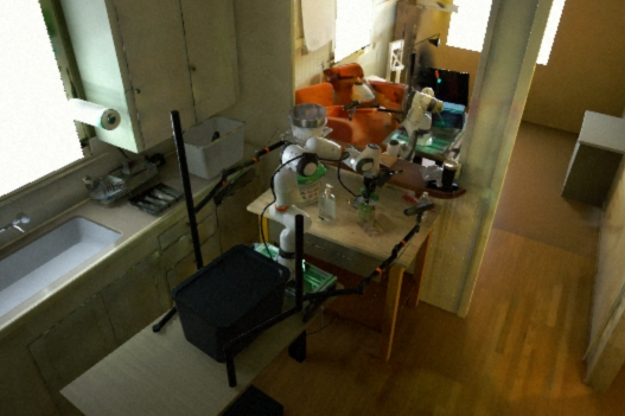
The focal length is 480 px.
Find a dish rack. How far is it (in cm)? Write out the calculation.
Location: (123, 184)
Edge pixels: (92, 190), (149, 157)
Size in pixels = sqrt((149 - 92)**2 + (190 - 157)**2) = 66 px
Real size ~ 39.8 cm
Distance from the camera = focal length * real size / size in pixels = 480 * 39.8 / 66 = 289.5 cm
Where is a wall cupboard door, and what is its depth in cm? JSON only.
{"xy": [204, 53], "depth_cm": 295.8}
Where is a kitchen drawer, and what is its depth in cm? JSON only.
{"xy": [180, 251], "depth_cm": 304.2}
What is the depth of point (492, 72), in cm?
256.5
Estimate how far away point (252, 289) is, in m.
2.19
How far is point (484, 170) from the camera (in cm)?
286.4
